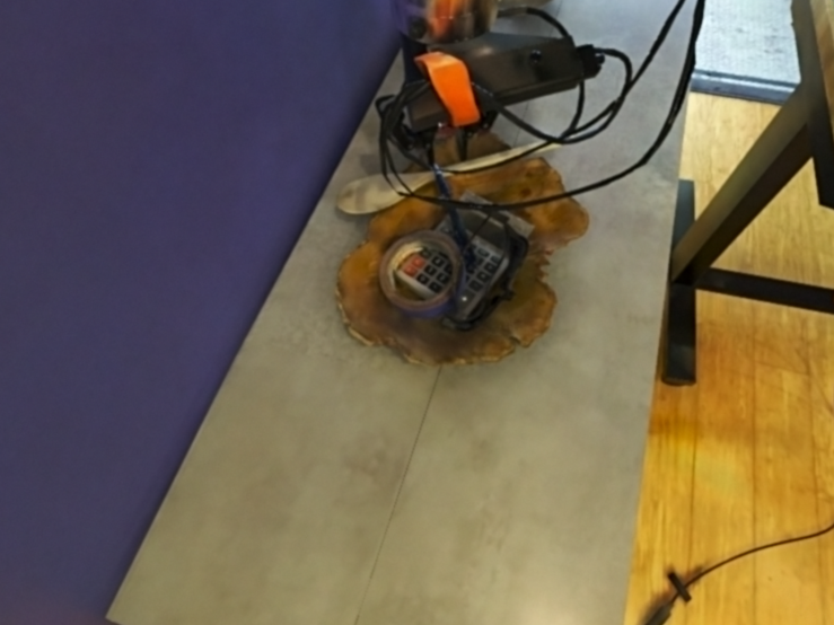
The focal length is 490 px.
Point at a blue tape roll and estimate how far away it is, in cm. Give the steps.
Location: (387, 285)
Edge pixels: (410, 316), (425, 231)
Apparent span = sqrt((425 - 410)^2 + (316 - 231)^2) = 86 px
Actual span: about 9.9 cm
Distance = focal length * actual span / apparent span = 490 * 9.9 / 86 = 56.4 cm
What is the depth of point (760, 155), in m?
0.919
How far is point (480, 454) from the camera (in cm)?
49.1
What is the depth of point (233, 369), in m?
0.541
